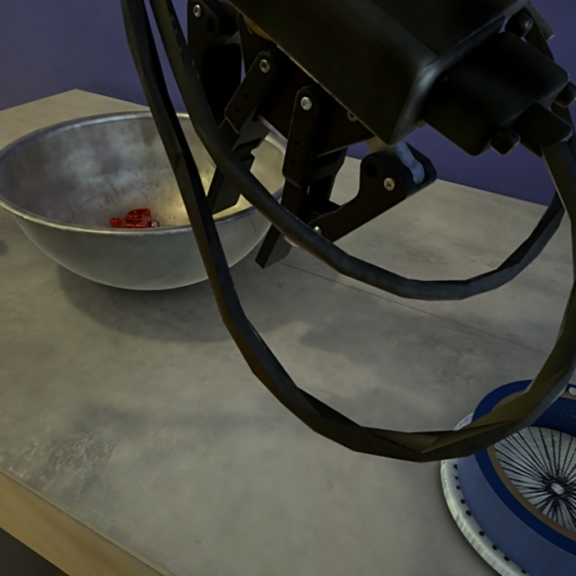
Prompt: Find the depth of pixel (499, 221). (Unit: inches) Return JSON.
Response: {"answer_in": 18.4}

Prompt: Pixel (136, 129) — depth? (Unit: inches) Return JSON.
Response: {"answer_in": 16.8}

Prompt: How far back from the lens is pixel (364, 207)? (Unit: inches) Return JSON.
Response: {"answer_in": 8.7}

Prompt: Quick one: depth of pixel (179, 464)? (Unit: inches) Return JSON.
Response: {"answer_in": 9.9}

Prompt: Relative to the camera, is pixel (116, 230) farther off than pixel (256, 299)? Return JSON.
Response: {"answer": false}

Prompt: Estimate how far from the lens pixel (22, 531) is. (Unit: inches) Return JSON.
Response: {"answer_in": 11.3}

